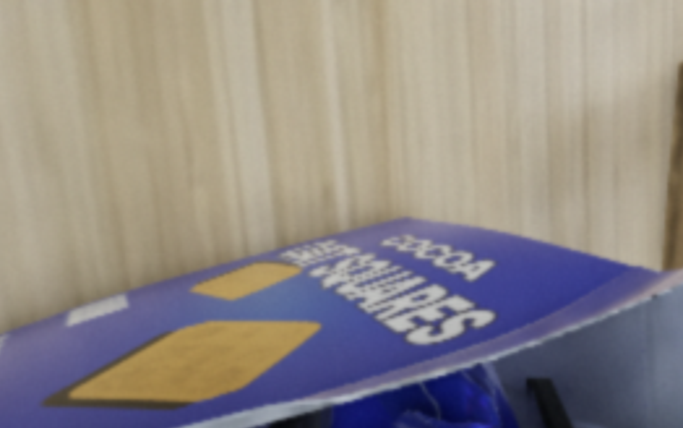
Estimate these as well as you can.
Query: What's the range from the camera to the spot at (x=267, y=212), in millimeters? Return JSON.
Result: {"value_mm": 240}
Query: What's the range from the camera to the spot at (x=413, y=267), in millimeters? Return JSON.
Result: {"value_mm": 182}
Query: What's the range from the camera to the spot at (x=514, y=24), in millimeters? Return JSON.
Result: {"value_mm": 283}
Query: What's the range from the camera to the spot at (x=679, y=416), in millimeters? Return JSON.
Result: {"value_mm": 139}
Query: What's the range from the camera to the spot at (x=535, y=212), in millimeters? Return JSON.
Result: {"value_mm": 297}
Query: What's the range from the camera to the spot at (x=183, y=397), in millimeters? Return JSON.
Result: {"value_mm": 120}
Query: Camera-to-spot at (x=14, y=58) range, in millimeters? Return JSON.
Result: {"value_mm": 206}
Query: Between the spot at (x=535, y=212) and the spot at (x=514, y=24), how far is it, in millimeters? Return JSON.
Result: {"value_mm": 100}
